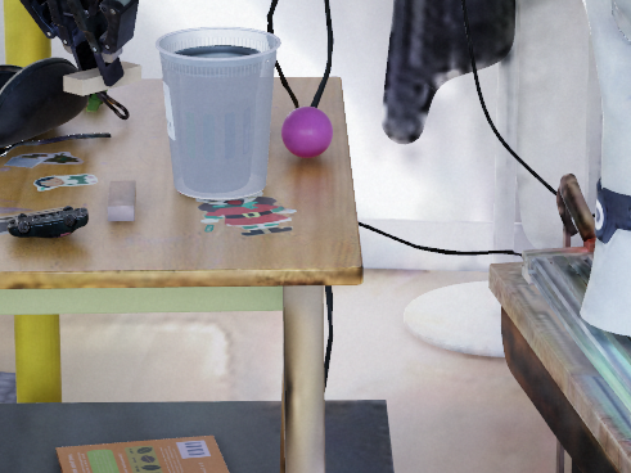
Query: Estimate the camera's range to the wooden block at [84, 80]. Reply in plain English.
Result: The depth is 2.54 m.
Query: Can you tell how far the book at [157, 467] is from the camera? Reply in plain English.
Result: Close to 3.38 m.
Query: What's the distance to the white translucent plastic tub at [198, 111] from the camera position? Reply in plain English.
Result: I'd say 2.61 m.
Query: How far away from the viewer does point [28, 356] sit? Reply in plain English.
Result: Point [28, 356] sits about 3.91 m away.
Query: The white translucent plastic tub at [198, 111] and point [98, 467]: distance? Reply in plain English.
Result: I get 0.88 m.
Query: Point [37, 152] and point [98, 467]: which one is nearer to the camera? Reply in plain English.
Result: Closer: point [37, 152]
